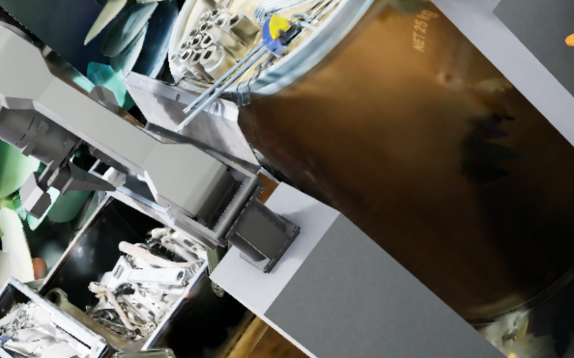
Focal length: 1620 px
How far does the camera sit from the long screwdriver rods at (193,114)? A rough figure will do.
2.0 meters.

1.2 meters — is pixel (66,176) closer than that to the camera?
Nope.

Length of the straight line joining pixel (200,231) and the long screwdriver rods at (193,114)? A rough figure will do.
0.3 meters.

